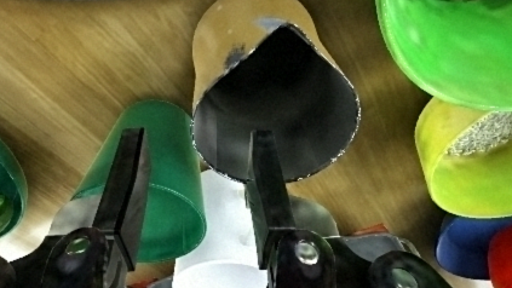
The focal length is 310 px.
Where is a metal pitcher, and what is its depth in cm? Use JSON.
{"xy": [260, 74], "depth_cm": 20.5}
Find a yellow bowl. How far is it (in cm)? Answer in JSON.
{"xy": [499, 167], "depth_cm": 23.9}
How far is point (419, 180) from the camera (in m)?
0.273
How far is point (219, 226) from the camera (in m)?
0.211
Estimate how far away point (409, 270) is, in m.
0.064
